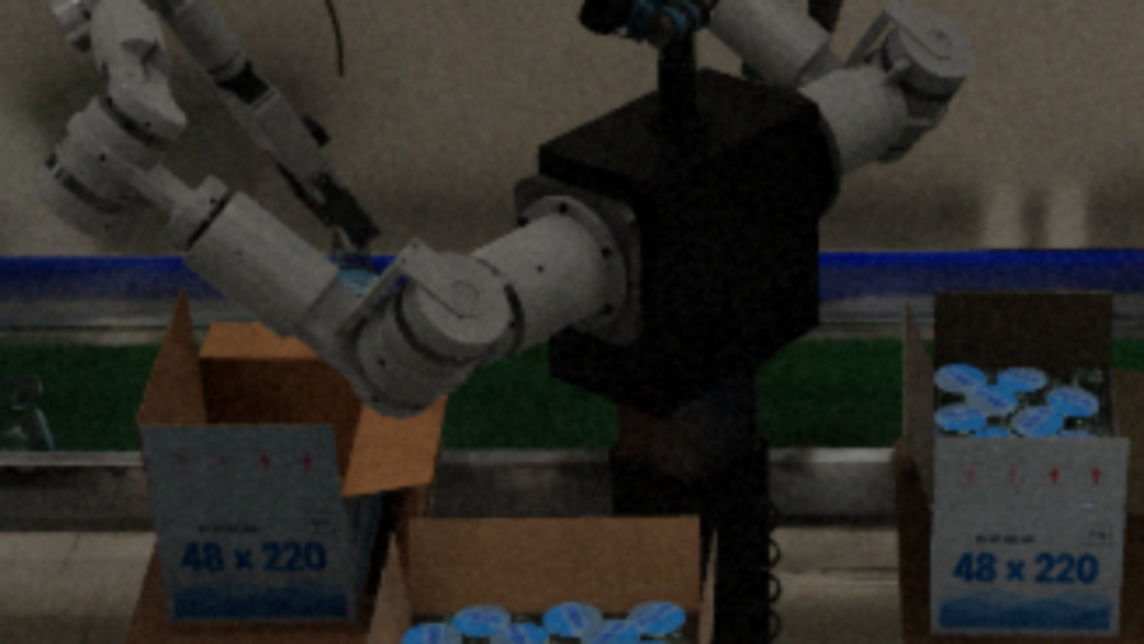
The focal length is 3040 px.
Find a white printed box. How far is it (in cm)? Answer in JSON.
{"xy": [1030, 467], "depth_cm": 335.0}
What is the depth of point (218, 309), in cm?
417.0
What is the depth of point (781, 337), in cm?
347.7
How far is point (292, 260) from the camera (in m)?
3.075
